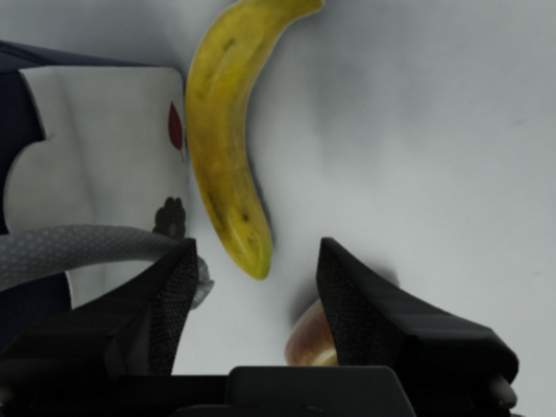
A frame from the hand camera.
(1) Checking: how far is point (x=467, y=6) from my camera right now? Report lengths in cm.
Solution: About 13.3 centimeters
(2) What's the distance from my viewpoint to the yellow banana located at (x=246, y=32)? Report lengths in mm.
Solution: About 129 millimeters
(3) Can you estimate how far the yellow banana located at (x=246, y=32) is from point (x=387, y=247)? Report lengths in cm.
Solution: About 16.6 centimeters
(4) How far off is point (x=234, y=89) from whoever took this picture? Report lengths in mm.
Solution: About 148 millimeters
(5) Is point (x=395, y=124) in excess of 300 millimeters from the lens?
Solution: No
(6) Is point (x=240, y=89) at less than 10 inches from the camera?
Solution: Yes
